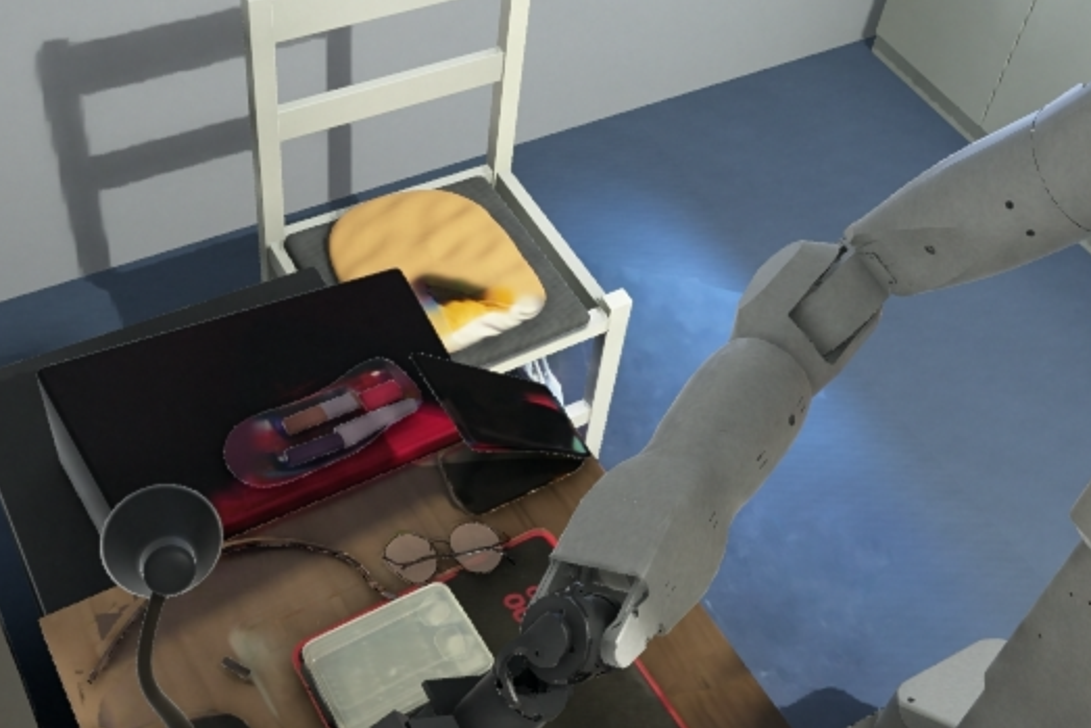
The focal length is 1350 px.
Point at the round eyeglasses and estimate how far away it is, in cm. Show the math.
Position in the image: (476, 555)
Opposite edges: (386, 561), (506, 543)
Apparent size = sqrt((506 - 386)^2 + (561 - 543)^2) = 121 px
True size ≈ 12.8 cm
Depth = focal length * true size / apparent size = 1350 * 12.8 / 121 = 142.8 cm
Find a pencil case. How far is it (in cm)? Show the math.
Position in the image: (257, 462)
Opposite edges: (229, 470), (413, 380)
Apparent size = sqrt((413 - 229)^2 + (470 - 380)^2) = 205 px
True size ≈ 23.4 cm
Depth = focal length * true size / apparent size = 1350 * 23.4 / 205 = 154.1 cm
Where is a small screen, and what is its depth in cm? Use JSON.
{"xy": [539, 428], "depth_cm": 152.2}
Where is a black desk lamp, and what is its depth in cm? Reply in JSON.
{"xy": [165, 530], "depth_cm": 105.6}
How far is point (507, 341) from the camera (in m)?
2.111
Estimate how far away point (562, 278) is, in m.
2.228
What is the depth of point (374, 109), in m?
2.144
